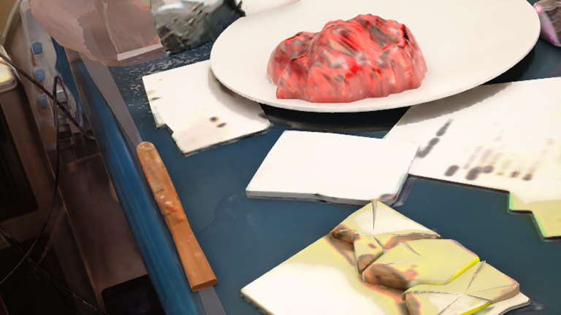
Checking: how far is the brown wooden spatula @ (191, 254) from my camera right now? Use a full sentence.
In camera coordinates, the brown wooden spatula @ (191, 254) has a depth of 45 centimetres.
Distance from camera: which is greater, the spot at (183, 65) or the spot at (318, 100)? Use a full sentence.
Of the spot at (183, 65) and the spot at (318, 100), the more distant from the viewpoint is the spot at (183, 65).
Tell me the distance from the viewpoint to the flat white sheet @ (226, 113). Use a full sentence.
The camera is separated from the flat white sheet @ (226, 113) by 60 centimetres.
Measure the straight-line distance from the red meat @ (382, 47) to the flat white sheet @ (226, 113). Use a full sentence.
The red meat @ (382, 47) and the flat white sheet @ (226, 113) sit about 12 centimetres from each other.
